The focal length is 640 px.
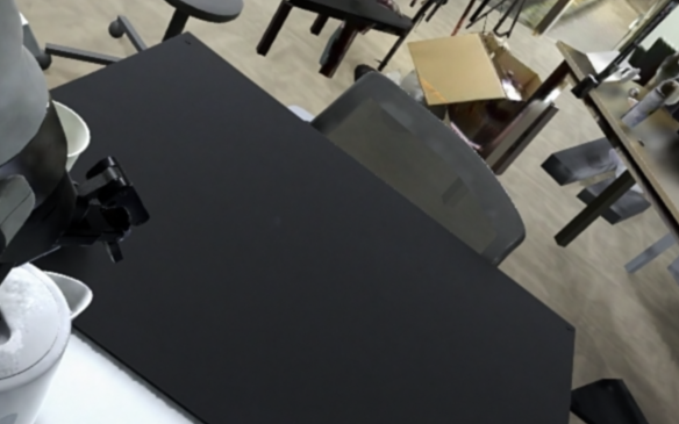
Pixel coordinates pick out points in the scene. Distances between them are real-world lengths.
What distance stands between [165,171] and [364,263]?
0.316m

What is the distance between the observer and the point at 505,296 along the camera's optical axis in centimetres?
110.9

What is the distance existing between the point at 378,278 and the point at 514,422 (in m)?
0.281

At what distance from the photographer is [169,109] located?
0.979 meters

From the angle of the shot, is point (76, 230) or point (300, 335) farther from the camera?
point (300, 335)

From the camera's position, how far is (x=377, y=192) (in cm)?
112.2

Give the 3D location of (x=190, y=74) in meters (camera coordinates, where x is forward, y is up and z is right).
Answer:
(1.069, 0.225, -0.244)

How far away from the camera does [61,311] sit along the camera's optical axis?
49.7cm

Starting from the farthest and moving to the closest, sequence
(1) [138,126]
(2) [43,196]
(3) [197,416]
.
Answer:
(1) [138,126] > (3) [197,416] > (2) [43,196]

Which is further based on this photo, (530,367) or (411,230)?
(411,230)

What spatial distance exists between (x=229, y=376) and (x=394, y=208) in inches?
19.44

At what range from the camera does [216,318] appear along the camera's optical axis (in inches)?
29.90

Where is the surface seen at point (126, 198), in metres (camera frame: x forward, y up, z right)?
(0.429, 0.009, -0.140)

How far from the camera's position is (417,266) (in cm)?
103.6

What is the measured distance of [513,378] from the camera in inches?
38.21

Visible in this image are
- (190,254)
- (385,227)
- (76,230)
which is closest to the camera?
(76,230)

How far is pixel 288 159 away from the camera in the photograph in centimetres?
105.2

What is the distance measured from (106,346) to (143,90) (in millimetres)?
453

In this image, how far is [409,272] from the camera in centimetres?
101.4

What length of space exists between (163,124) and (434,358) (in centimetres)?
51.6

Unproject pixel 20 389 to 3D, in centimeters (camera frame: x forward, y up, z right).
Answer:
(44.9, -12.2, -21.9)

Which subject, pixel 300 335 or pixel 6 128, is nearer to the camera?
pixel 6 128

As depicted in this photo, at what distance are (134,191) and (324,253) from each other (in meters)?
0.528
